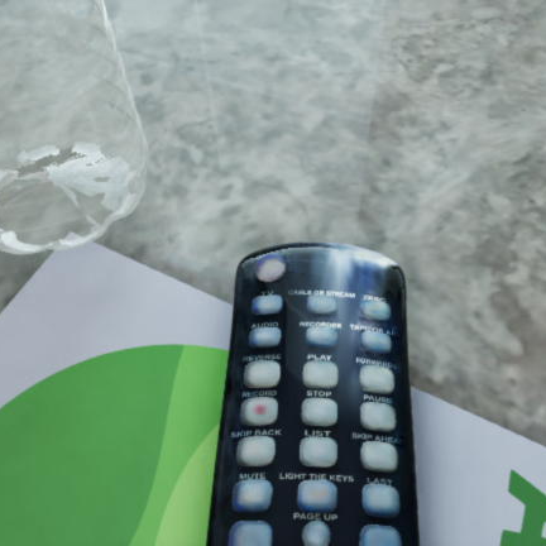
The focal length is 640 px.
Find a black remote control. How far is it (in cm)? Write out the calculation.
Position in the image: (340, 363)
Opposite edges: (224, 393), (410, 393)
Size in pixels = 410 - 224 = 186 px
Actual size ~ 4.7 cm
Depth = focal length * actual size / size in pixels = 640 * 4.7 / 186 = 16.2 cm
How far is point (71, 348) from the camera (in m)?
0.19
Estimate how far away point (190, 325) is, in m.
0.19
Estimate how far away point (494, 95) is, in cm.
24.9
